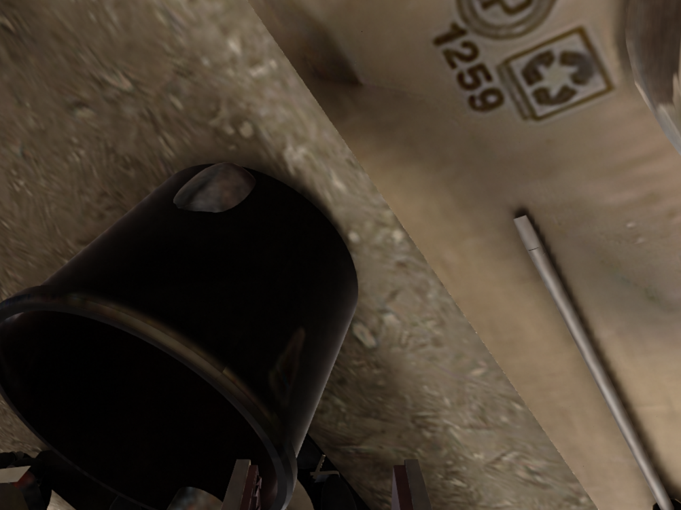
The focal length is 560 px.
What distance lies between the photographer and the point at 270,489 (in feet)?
0.727

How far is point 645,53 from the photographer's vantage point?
14.1cm

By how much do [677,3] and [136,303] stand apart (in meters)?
0.162

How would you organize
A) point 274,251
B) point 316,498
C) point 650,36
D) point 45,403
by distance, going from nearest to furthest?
point 650,36
point 274,251
point 45,403
point 316,498

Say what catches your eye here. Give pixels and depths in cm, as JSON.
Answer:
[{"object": "black container", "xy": [213, 345], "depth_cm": 18.0}]

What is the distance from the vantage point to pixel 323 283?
0.775ft

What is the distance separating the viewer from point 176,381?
0.295 metres

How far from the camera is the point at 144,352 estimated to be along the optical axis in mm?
292

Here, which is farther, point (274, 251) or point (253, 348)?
point (274, 251)

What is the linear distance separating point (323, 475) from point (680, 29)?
0.969 feet

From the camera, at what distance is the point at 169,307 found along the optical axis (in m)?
0.181

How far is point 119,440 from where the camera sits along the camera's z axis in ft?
0.866

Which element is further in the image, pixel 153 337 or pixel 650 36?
pixel 153 337

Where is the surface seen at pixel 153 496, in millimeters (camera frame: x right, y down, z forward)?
(-87, 112, 252)

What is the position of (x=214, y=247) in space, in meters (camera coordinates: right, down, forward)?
(-0.047, -0.003, 0.208)

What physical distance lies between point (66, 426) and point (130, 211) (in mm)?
104

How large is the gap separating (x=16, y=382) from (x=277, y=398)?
0.120 m

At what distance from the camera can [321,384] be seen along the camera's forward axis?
0.231 m
